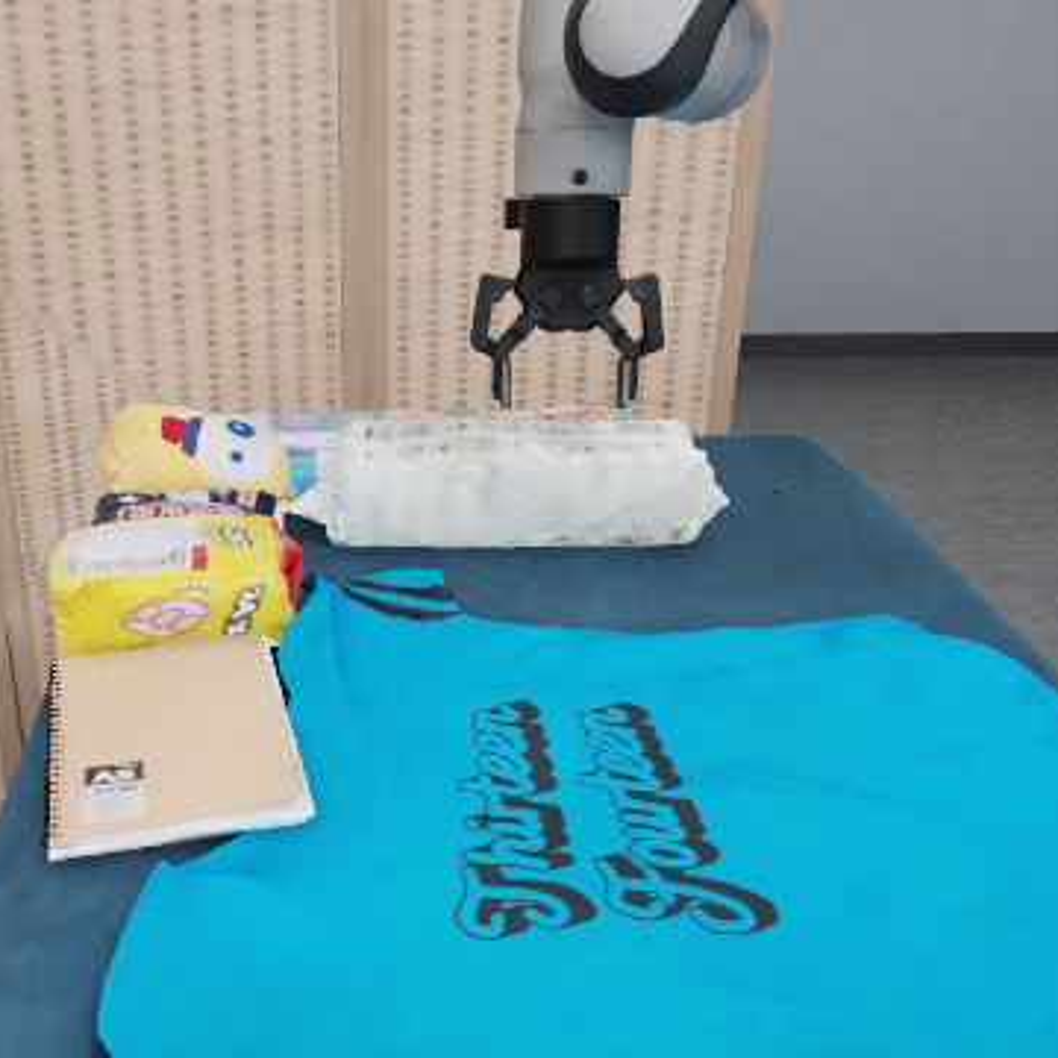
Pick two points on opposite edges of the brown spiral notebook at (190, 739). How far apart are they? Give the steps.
Actual span: about 15.1 cm
Endpoints: (47, 761), (290, 725)
Span in pixels = sqrt((290 - 47)^2 + (761 - 725)^2) = 246 px
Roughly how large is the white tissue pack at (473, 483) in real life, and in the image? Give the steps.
Actual span: about 33.5 cm
Endpoints: (314, 483), (713, 483)
Span in pixels = 713 - 314 = 399 px
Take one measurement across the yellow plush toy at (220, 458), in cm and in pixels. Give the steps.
Actual span: about 15.9 cm
Endpoints: (103, 444), (287, 467)
Span in pixels = sqrt((287 - 103)^2 + (467 - 444)^2) = 185 px
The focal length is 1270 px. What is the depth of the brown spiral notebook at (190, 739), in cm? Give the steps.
Depth = focal length * actual span / span in pixels = 1270 * 15.1 / 246 = 78.0 cm
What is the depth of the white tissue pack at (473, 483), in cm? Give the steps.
Depth = focal length * actual span / span in pixels = 1270 * 33.5 / 399 = 106.6 cm
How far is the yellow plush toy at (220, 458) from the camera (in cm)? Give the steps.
Depth = focal length * actual span / span in pixels = 1270 * 15.9 / 185 = 109.2 cm
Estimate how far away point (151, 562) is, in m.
0.906
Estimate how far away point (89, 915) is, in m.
0.672
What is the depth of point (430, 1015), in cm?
60.0
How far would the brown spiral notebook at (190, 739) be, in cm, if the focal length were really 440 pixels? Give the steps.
Depth = focal length * actual span / span in pixels = 440 * 15.1 / 246 = 27.0 cm
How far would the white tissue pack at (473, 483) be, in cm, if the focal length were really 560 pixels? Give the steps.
Depth = focal length * actual span / span in pixels = 560 * 33.5 / 399 = 47.0 cm
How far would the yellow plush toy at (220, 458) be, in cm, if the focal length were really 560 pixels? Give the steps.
Depth = focal length * actual span / span in pixels = 560 * 15.9 / 185 = 48.1 cm
